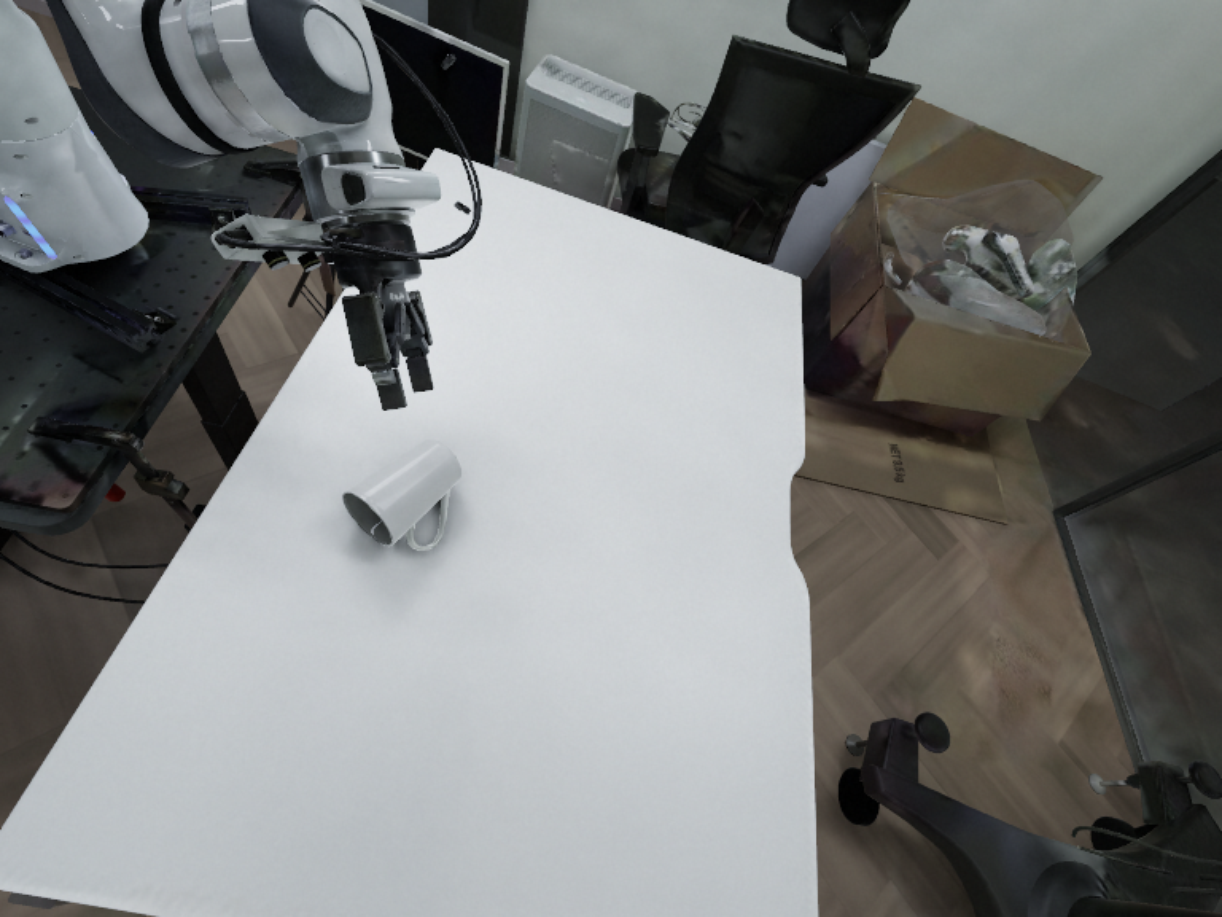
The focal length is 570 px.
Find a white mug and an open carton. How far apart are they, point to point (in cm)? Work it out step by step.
White mug: at (404, 481), depth: about 68.8 cm
Open carton: at (950, 309), depth: about 176.6 cm
Gap in the image plane: about 138.0 cm
Depth gap = 176.6 - 68.8 = 107.8 cm
Distance = sqrt(gap in the image plane^2 + depth gap^2) = sqrt(138.0^2 + 107.8^2) = 175.1 cm
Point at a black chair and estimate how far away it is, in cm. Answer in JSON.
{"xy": [772, 163], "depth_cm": 142.7}
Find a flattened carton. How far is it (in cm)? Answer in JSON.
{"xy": [887, 459], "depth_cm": 206.1}
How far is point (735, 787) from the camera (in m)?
0.687
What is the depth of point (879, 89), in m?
1.233
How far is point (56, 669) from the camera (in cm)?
115.4
